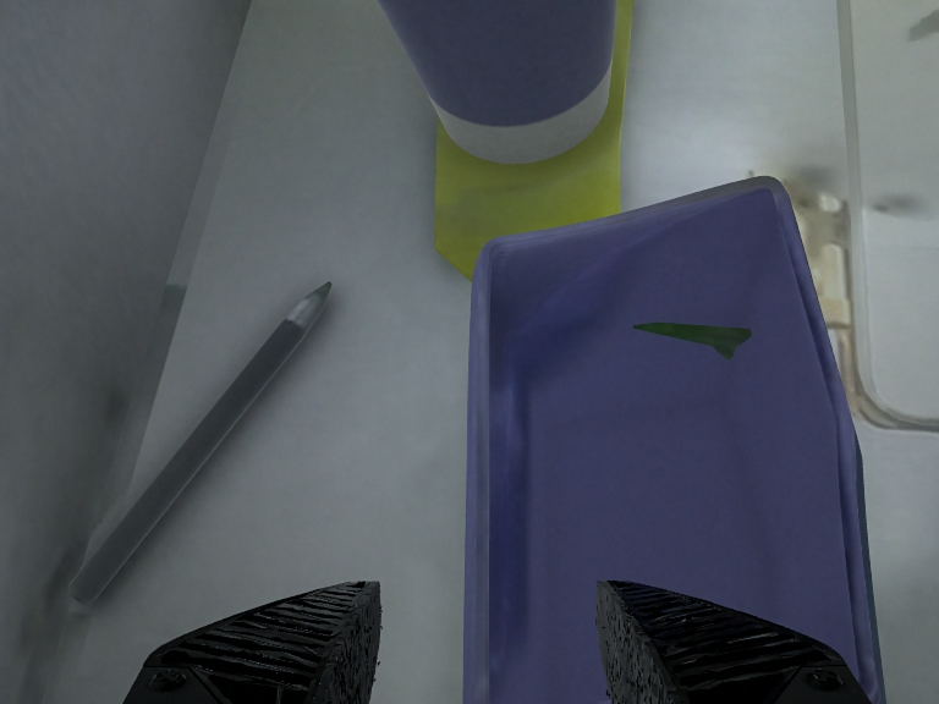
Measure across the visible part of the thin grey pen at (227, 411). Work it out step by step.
True size ~ 12.8 cm
Opposite edges: (75, 600), (331, 283)
Apparent size = sqrt((331 - 75)**2 + (600 - 283)**2) = 407 px
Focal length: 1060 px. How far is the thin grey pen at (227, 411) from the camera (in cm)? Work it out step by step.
Depth = focal length * true size / apparent size = 1060 * 12.8 / 407 = 33.3 cm
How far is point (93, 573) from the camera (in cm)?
31.9
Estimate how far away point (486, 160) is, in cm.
37.7
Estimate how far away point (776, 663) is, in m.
0.15
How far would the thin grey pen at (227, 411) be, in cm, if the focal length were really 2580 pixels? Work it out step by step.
Depth = focal length * true size / apparent size = 2580 * 12.8 / 407 = 81.1 cm
